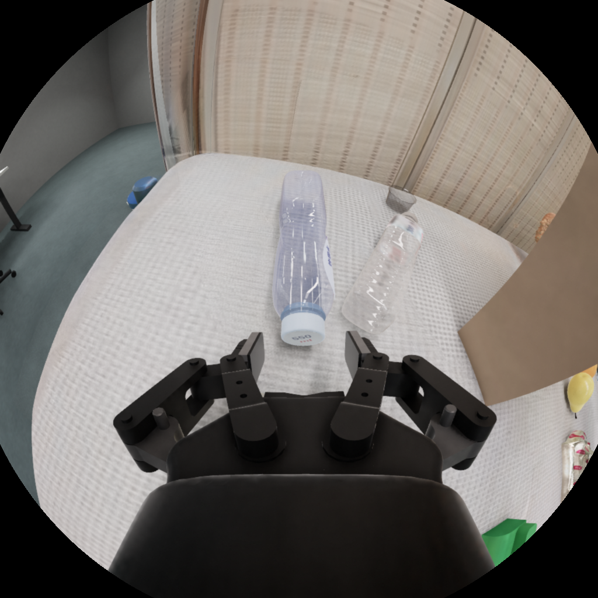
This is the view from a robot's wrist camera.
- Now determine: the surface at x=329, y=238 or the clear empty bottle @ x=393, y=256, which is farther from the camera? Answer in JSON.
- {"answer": "surface at x=329, y=238"}
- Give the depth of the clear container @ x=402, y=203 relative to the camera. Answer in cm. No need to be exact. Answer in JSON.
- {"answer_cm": 35}
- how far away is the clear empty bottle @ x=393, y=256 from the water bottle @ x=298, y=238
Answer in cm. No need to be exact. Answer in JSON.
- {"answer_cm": 10}
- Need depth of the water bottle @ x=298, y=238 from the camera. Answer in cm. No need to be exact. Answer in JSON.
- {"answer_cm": 21}
